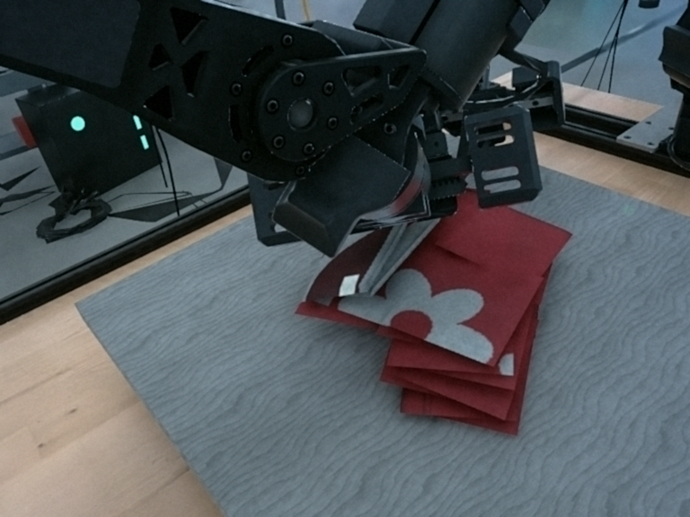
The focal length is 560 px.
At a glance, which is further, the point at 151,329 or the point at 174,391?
the point at 151,329

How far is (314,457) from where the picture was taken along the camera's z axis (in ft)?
1.130

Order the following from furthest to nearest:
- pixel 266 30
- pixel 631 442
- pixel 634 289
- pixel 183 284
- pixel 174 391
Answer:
pixel 183 284 → pixel 634 289 → pixel 174 391 → pixel 631 442 → pixel 266 30

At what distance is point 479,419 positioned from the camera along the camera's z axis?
1.144 feet

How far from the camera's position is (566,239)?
1.439 ft

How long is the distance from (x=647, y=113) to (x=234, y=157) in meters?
0.816

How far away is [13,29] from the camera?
6.12 inches

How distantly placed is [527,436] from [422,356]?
79mm

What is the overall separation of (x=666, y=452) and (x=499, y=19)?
259 mm

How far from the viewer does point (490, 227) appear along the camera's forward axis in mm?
442

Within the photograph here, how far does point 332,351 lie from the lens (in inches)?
16.26

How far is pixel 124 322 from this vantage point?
0.463m

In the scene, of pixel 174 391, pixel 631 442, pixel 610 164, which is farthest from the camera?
pixel 610 164

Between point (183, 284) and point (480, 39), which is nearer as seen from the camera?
point (480, 39)

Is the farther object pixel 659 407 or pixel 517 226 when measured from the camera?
pixel 517 226

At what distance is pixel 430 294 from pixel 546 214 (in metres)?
0.197

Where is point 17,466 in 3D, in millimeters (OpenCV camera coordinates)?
(-265, 168, 452)

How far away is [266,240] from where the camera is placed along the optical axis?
1.234 ft

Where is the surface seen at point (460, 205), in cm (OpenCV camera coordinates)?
(9.8, -4.5, 47.3)

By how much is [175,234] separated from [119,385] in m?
0.230

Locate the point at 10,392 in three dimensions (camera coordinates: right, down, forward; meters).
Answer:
(-0.310, 0.124, 0.518)

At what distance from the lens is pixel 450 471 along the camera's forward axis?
327 millimetres

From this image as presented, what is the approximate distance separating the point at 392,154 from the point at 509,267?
0.624ft
